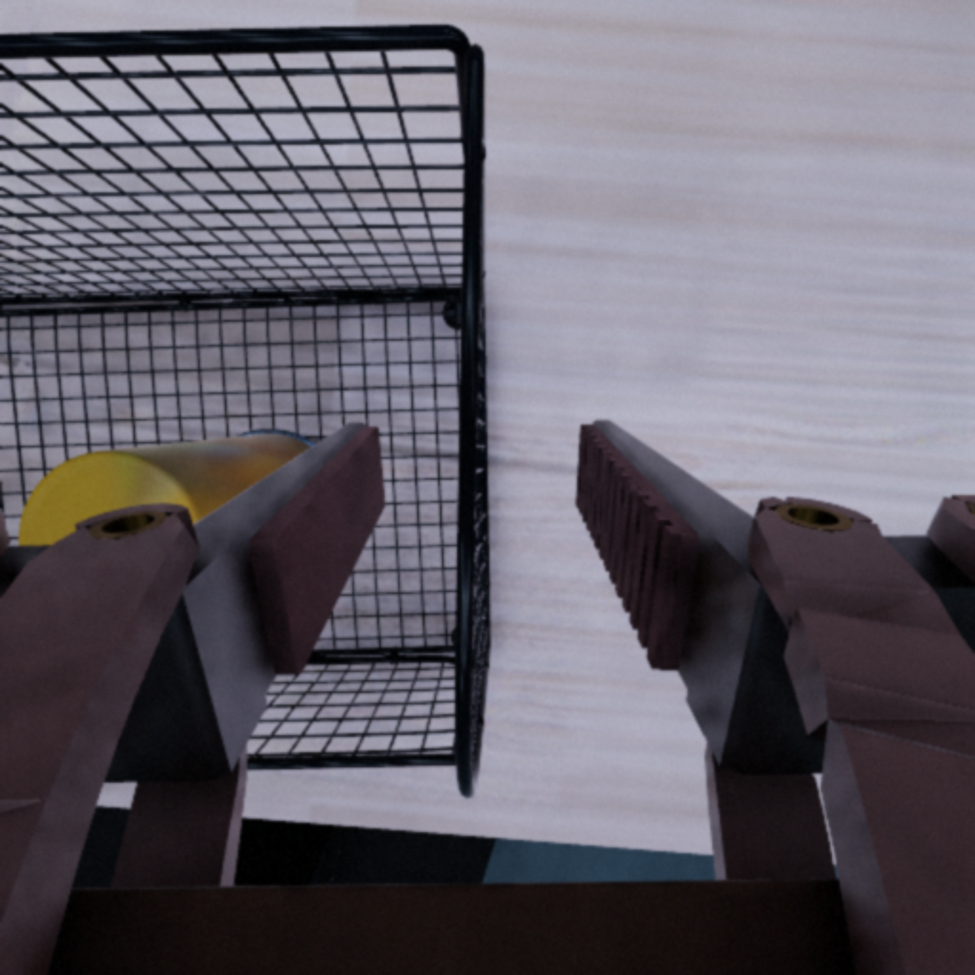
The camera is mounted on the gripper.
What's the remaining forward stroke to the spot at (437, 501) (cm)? 13.9 centimetres
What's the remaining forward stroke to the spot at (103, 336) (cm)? 16.7 centimetres
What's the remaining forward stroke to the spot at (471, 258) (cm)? 0.7 centimetres
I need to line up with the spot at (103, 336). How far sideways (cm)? left 20.5 centimetres
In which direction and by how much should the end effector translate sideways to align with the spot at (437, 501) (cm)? left 2.5 centimetres
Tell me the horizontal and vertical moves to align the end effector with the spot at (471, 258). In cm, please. left 0.2 centimetres / up 4.4 centimetres
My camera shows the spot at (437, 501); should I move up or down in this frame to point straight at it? down
